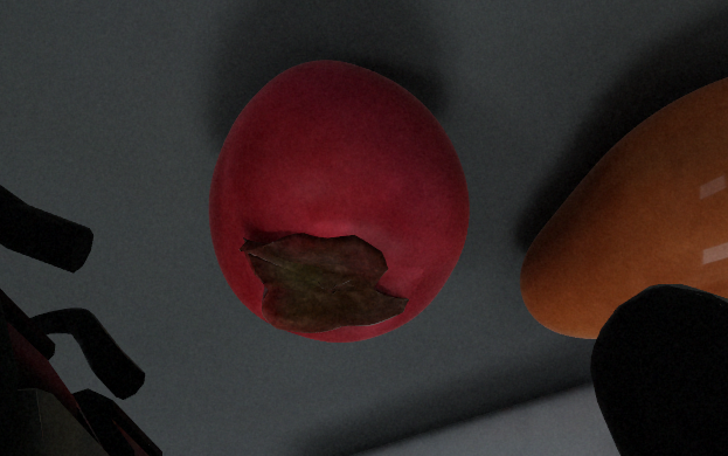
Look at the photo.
additional distance the spot at pixel 154,365 beyond the spot at pixel 521,223:
67 millimeters
the red tomato at pixel 358,160 distance from lens:
151 millimeters
nearer the camera, the spot at pixel 310,151 or the spot at pixel 286,291:
the spot at pixel 310,151
camera depth of the spot at pixel 421,1:
182 millimeters
distance from the red tomato at pixel 358,160 to the spot at pixel 385,198:
11 millimeters
proximity winner the spot at pixel 521,317 vs the spot at pixel 385,198:
the spot at pixel 385,198
real distance the spot at pixel 286,291 to the spot at pixel 521,317:
162 millimeters
the spot at pixel 421,1 to the spot at pixel 154,365 straight line:
236 millimeters
